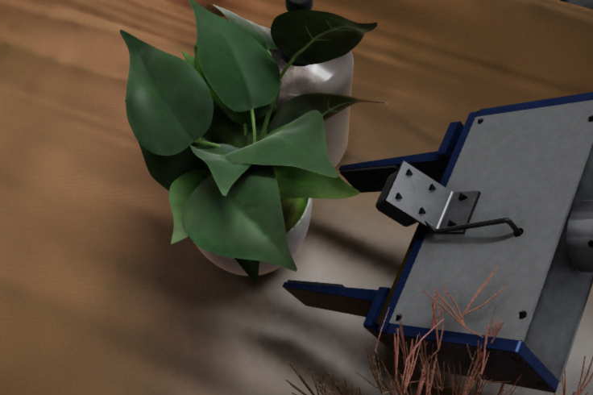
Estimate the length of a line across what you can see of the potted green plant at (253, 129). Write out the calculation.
Physical span: about 17.4 cm
Opposite edges: (248, 20), (261, 274)
Apparent span = sqrt((261 - 248)^2 + (274 - 20)^2) = 254 px
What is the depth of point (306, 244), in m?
0.560
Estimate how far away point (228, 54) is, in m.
0.434
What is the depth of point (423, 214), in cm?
38.3
